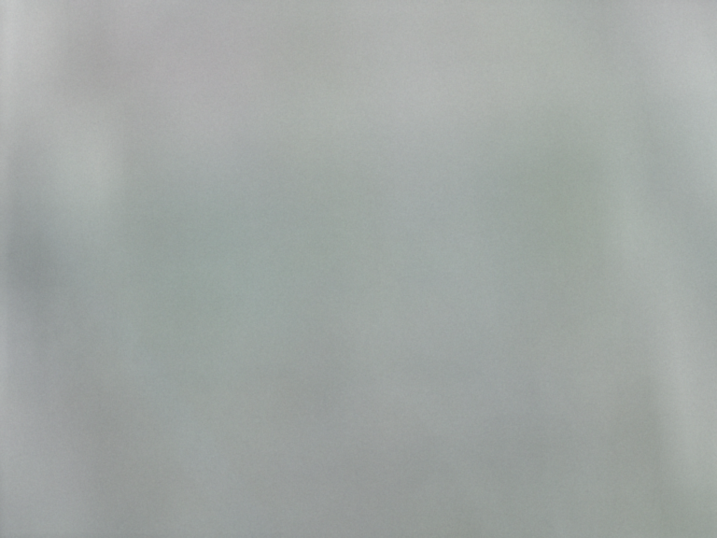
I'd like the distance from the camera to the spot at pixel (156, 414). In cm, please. 5.0 cm.
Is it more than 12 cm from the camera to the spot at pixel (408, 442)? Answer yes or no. No.
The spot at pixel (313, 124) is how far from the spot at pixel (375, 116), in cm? 0.6 cm.
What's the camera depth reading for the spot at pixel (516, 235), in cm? 5.0 cm.
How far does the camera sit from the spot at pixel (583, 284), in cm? 5.0 cm.
